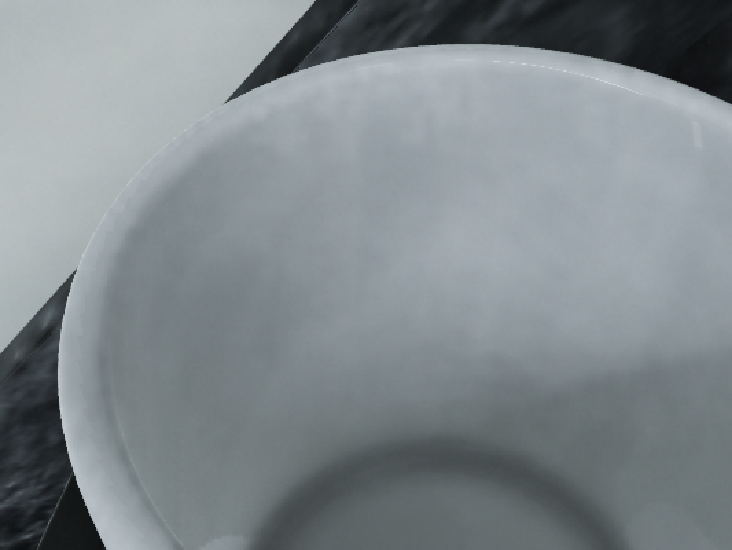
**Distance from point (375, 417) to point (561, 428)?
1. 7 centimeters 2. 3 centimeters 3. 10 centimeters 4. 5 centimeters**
2. 3 centimeters

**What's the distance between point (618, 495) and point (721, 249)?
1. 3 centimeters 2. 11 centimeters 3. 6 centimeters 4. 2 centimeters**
3. 6 centimeters

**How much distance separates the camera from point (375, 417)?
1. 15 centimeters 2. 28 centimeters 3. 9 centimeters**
1. 15 centimeters

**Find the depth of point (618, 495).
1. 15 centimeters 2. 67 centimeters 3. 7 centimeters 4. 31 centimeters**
1. 15 centimeters

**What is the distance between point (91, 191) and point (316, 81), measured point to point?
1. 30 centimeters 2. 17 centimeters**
2. 17 centimeters

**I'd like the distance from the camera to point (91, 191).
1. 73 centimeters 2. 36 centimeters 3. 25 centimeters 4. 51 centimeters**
3. 25 centimeters

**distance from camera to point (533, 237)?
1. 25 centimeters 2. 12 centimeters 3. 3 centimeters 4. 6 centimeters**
2. 12 centimeters

